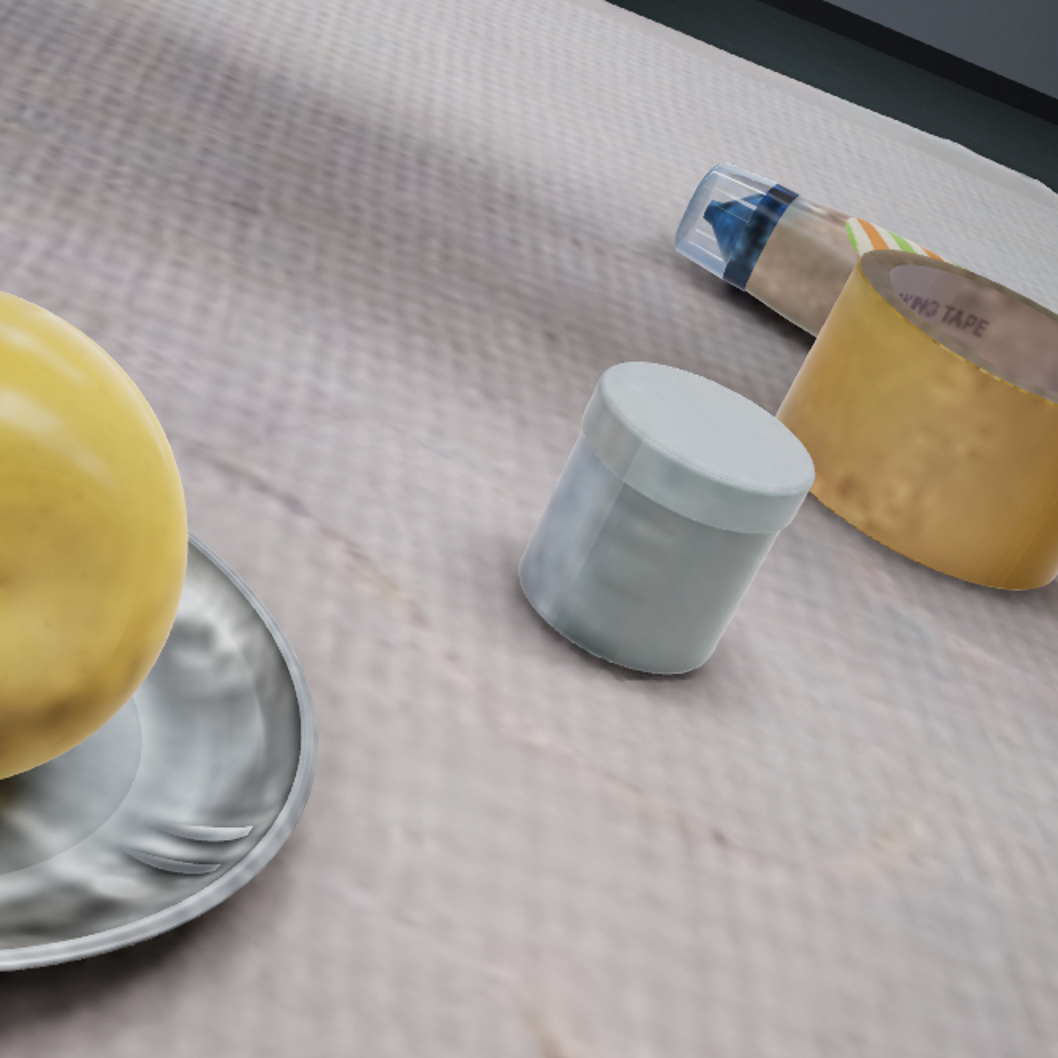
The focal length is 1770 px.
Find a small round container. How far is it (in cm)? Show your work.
Position in the image: (682, 593)
Edges: (539, 518), (732, 615)
Size in the image = √((732 − 539)² + (615 − 518)²) = 216 px
Real size ≈ 4.6 cm
Depth = focal length × real size / size in the image = 1770 × 4.6 / 216 = 37.7 cm
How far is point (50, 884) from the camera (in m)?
0.257
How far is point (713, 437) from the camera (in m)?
0.366
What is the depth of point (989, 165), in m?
0.999
